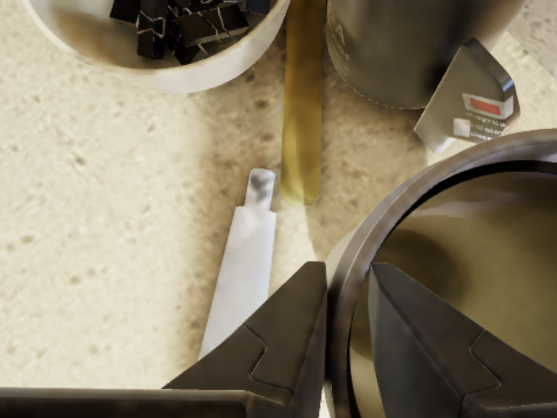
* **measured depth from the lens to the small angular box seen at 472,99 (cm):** 24.3
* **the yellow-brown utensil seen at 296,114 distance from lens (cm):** 33.8
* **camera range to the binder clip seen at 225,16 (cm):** 32.9
